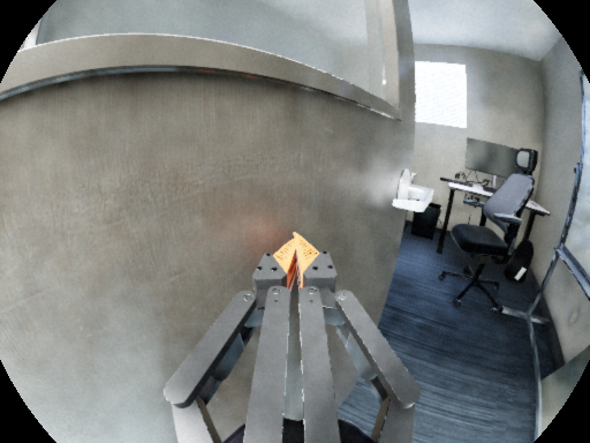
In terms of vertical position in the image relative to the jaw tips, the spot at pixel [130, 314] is further down.
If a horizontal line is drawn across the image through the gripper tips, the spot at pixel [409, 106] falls above it.
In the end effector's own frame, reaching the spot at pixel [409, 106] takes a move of 0.250m right, 0.158m up and 0.293m forward.
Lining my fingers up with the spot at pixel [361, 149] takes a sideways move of 0.085m right.
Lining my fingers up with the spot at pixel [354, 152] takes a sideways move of 0.073m right.
